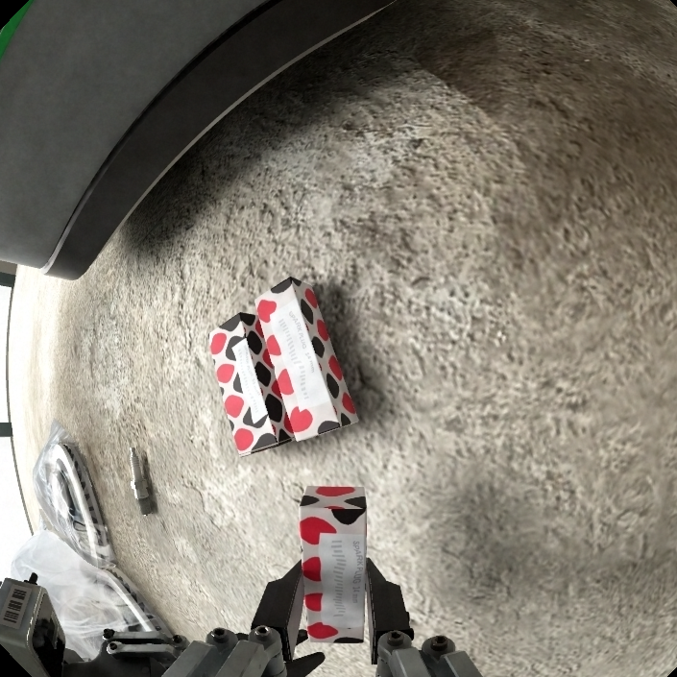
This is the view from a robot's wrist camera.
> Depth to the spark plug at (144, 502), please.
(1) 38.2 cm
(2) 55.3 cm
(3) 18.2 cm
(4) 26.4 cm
4
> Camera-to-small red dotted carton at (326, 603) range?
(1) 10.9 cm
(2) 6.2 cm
1
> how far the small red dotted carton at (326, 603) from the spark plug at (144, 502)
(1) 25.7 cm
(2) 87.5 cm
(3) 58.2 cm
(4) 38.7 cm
1
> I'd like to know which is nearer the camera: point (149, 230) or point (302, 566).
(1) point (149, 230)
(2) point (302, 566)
2
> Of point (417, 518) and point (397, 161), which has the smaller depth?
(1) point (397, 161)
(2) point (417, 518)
2
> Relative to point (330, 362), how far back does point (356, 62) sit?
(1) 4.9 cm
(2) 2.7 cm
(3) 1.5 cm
2
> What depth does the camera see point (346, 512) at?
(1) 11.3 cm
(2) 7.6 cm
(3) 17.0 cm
1
